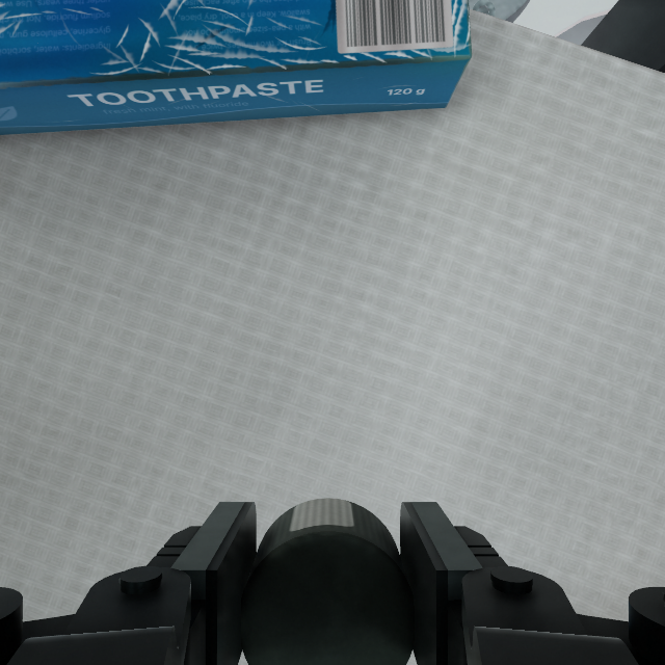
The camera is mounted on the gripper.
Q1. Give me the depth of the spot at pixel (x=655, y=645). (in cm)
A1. approx. 6.1cm

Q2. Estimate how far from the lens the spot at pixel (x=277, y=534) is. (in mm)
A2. approx. 104mm

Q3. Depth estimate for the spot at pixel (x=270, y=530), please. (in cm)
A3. approx. 11.3cm

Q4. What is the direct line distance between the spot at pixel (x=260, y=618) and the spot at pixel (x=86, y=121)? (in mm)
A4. approx. 204mm

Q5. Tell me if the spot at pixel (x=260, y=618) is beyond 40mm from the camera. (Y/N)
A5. Y

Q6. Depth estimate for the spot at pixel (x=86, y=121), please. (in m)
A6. approx. 0.225m

